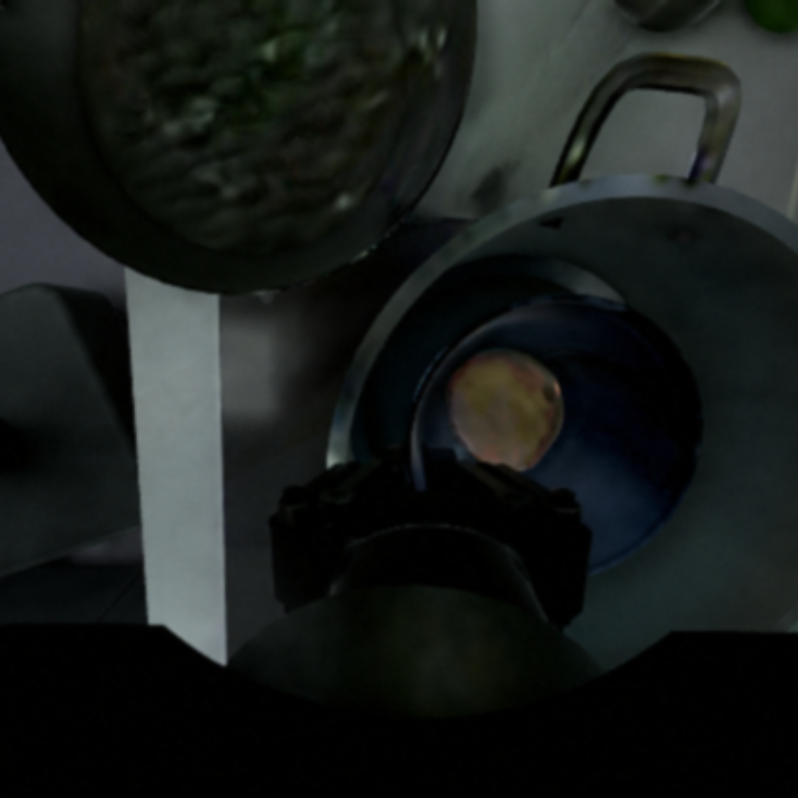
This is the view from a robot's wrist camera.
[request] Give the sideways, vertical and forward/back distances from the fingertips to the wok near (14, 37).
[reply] The TCP reaches the wok near (14, 37) after a tool-frame translation of 269 mm left, 254 mm up and 85 mm forward.
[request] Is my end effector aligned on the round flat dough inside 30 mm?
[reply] No.
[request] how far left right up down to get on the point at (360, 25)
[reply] To aim the arm at the point at (360, 25), jog it 40 mm left and 279 mm up.
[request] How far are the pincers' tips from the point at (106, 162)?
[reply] Measured at the fingertips, my distance to the point at (106, 162) is 322 mm.
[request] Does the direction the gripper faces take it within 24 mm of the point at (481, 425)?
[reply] No.
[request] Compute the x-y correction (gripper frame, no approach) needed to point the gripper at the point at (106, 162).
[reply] Aligning the claw with the point at (106, 162) in the end effector's frame takes 235 mm left and 188 mm up.
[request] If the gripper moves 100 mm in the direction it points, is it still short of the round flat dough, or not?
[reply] No.
